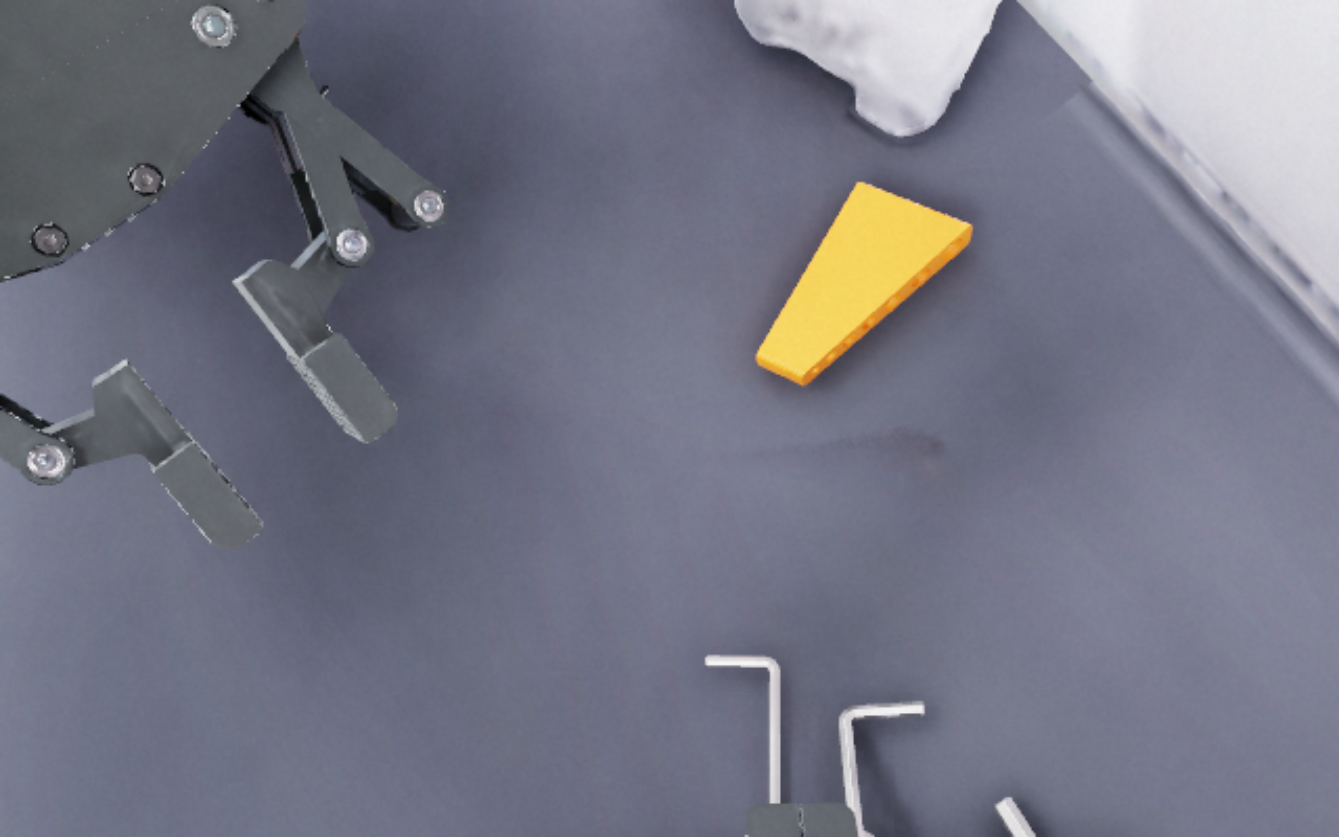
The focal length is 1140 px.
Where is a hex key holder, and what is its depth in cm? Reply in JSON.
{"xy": [850, 268], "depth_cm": 29.2}
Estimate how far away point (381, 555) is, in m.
0.29
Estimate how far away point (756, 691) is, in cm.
26.1
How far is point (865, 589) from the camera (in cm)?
26.7
